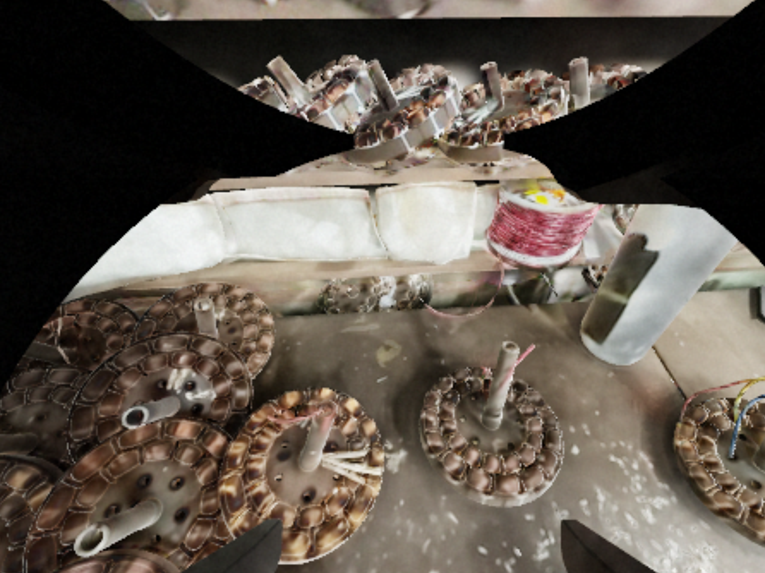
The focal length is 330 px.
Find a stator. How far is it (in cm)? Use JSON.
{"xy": [263, 457], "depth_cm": 28.6}
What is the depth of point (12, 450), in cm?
29.2
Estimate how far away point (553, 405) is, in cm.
37.6
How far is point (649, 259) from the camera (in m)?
0.301
